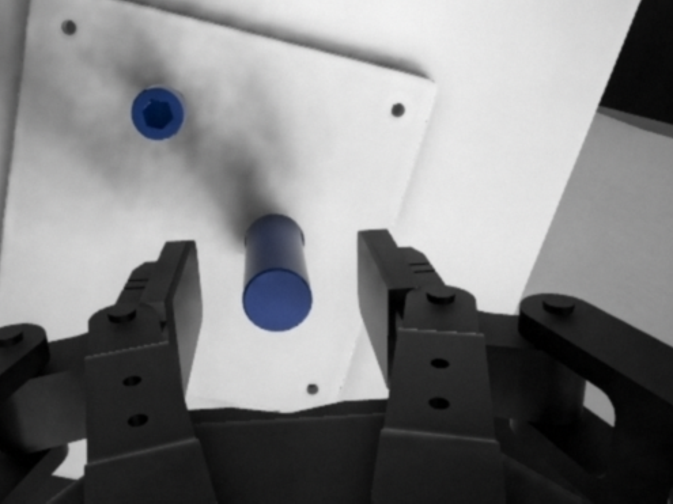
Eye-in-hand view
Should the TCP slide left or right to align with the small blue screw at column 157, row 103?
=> left
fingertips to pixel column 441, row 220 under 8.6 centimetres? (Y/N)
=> Y
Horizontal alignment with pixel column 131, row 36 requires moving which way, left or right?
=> left
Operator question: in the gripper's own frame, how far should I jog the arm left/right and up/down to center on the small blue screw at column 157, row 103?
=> left 3.0 centimetres, up 3.9 centimetres
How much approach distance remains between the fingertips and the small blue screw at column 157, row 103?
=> about 2.0 centimetres
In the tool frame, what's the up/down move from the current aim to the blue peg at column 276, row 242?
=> up 0.6 centimetres
